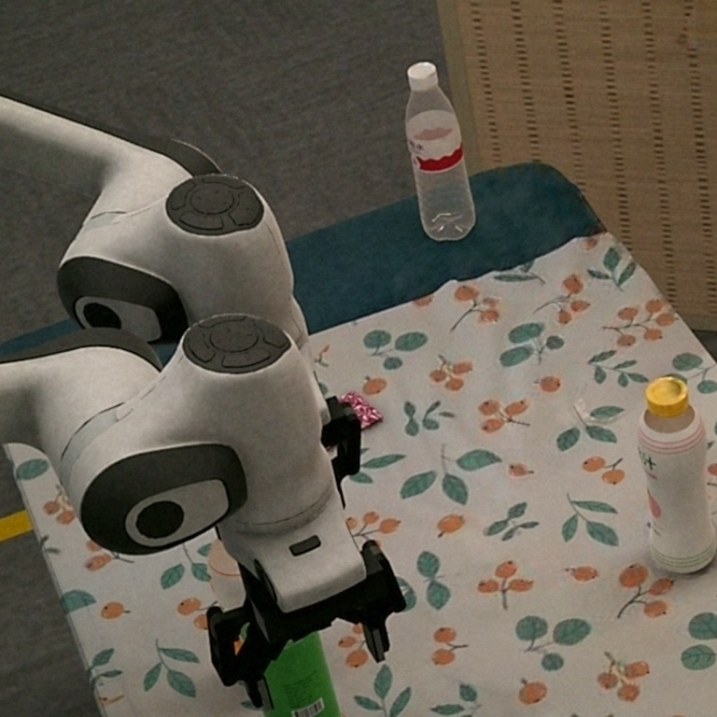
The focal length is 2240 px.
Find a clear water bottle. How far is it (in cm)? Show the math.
Pixel: (443, 145)
Opposite edges: (412, 167), (463, 158)
Size in the image = sqrt((463 - 412)^2 + (167 - 158)^2) = 52 px
Real size ≈ 5.9 cm
Distance from the camera = focal length * real size / size in the image = 2240 * 5.9 / 52 = 254.2 cm
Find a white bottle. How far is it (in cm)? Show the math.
Pixel: (664, 466)
Opposite edges: (647, 492), (707, 486)
Size in the image = sqrt((707 - 647)^2 + (492 - 486)^2) = 60 px
Real size ≈ 5.7 cm
Distance from the camera = focal length * real size / size in the image = 2240 * 5.7 / 60 = 212.8 cm
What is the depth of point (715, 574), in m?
2.133
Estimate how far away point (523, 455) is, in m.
2.297
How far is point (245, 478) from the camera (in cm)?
149.1
